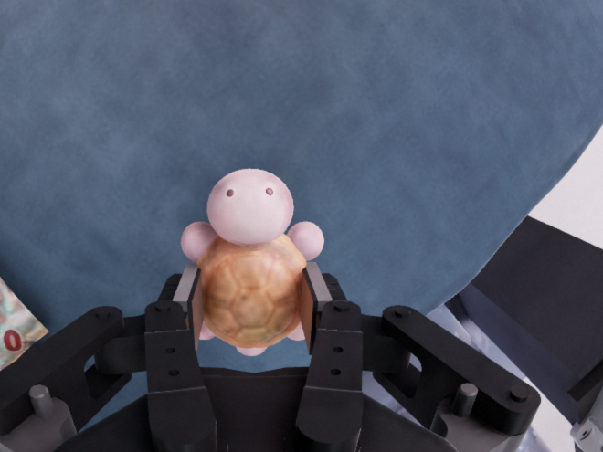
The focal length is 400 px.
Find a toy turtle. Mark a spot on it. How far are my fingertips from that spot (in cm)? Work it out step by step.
Where the fingertips would meet: at (251, 289), depth ~ 15.8 cm
Toy turtle: at (239, 258), depth ~ 14.6 cm
Ahead = object depth - fingertip depth = 14.6 - 15.8 = -1.2 cm
Right of the fingertips ~ -0.5 cm
Down from the fingertips ~ -1.5 cm
Total distance = sqrt(ahead**2 + right**2 + down**2) = sqrt((-1.2)**2 + (-0.5)**2 + (-1.5)**2) = 2.0 cm
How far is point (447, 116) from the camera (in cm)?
19.8
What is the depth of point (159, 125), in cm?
19.7
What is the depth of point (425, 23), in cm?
18.9
